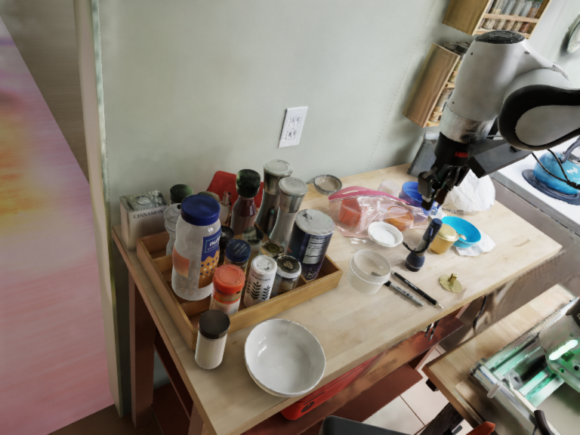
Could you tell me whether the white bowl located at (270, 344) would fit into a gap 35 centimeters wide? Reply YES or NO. YES
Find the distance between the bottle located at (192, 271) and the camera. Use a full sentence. Relative to the camera, the bottle located at (192, 271) sits at a depth of 71.0 centimeters.
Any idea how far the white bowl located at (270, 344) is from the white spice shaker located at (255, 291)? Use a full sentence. The 3D distance between the white bowl located at (270, 344) and the white spice shaker located at (255, 291) comes to 10.1 centimeters.
